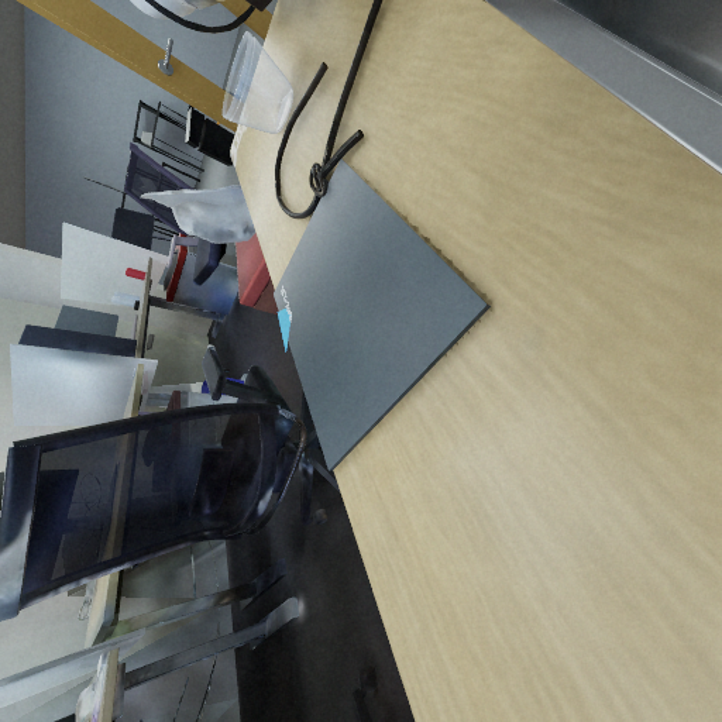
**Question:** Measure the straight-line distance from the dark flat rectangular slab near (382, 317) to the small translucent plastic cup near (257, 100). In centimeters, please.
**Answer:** My estimate is 36.8 cm.

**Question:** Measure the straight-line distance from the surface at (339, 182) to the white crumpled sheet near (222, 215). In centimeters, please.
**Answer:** My estimate is 73.9 cm.

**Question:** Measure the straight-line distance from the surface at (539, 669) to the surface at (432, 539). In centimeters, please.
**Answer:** My estimate is 5.5 cm.

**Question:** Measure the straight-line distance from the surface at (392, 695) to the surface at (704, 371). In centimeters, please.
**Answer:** My estimate is 144.0 cm.

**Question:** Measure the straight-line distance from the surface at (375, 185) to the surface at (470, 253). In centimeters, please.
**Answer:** My estimate is 11.6 cm.

